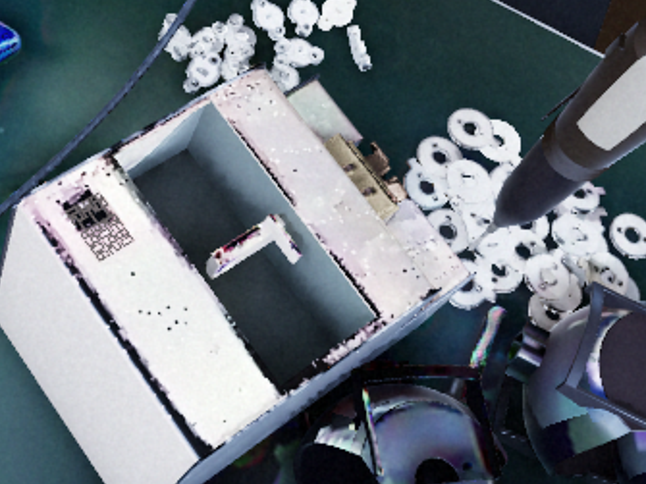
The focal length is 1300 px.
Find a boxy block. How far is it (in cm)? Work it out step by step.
Location: (301, 240)
Edges: (115, 143), (307, 406)
Size in the image = √((307 − 115)² + (406 − 143)²) = 326 px
Physical size ≈ 14.0 cm
Depth = focal length × physical size ÷ size in the image = 1300 × 14.0 ÷ 326 = 55.8 cm
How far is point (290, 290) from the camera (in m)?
0.586
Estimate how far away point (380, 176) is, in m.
0.643
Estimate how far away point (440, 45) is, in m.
0.784
